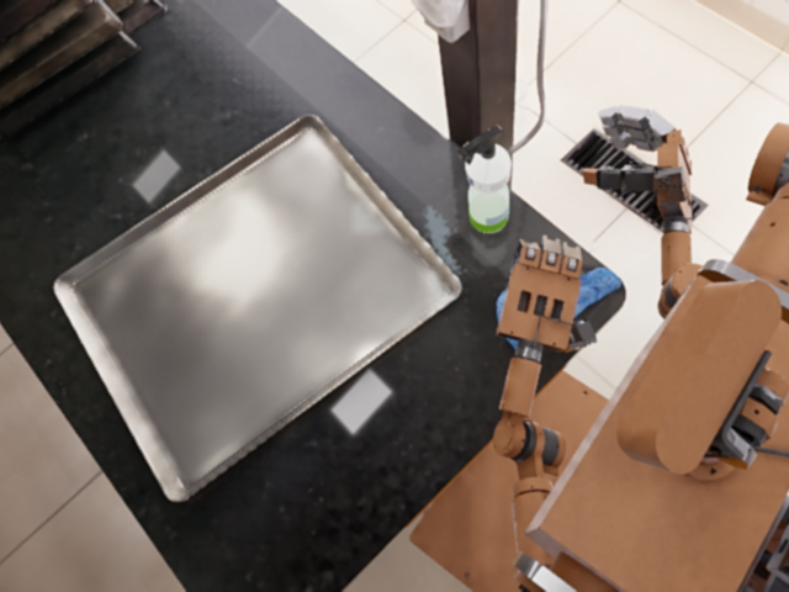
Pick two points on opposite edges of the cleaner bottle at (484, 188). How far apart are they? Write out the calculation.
True size ≈ 7.1 cm
Opposite edges: (470, 188), (507, 188)
Size in pixels = 507 - 470 = 37 px
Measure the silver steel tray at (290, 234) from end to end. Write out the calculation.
True size ≈ 68.0 cm
Opposite edges: (112, 395), (383, 193)
Size in pixels = sqrt((383 - 112)^2 + (395 - 193)^2) = 338 px
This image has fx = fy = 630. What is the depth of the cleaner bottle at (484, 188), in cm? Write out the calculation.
Depth = focal length * true size / size in pixels = 630 * 7.1 / 37 = 120.9 cm
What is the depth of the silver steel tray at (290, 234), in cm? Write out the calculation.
Depth = focal length * true size / size in pixels = 630 * 68.0 / 338 = 126.7 cm
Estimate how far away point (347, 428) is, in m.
1.189
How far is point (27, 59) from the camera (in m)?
1.456
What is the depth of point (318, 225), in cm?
135.7
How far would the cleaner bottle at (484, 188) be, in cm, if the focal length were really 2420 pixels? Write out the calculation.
Depth = focal length * true size / size in pixels = 2420 * 7.1 / 37 = 464.4 cm
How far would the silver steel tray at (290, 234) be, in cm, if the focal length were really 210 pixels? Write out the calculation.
Depth = focal length * true size / size in pixels = 210 * 68.0 / 338 = 42.2 cm
